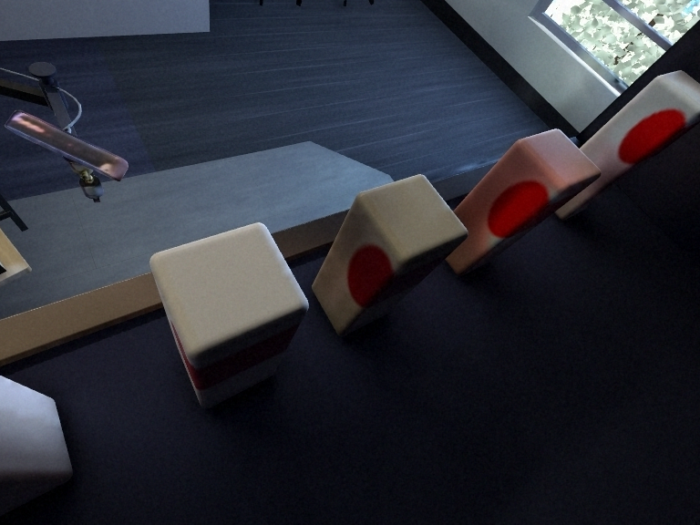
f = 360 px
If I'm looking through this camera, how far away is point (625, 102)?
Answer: 13.1 inches
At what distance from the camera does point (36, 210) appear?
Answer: 65.0 inches
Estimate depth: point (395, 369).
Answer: 7.8 inches
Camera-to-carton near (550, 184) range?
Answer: 6.8 inches
